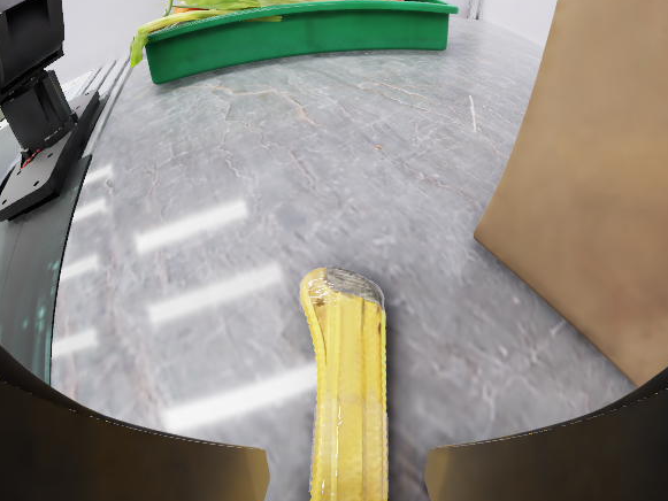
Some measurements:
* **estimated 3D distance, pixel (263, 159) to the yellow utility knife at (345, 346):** 131 millimetres
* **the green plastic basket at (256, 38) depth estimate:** 279 millimetres
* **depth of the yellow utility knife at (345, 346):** 105 millimetres
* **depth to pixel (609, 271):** 87 millimetres
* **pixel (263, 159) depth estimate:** 189 millimetres
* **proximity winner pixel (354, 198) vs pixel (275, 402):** Pixel (275, 402)
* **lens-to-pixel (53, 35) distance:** 143 millimetres
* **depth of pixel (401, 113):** 222 millimetres
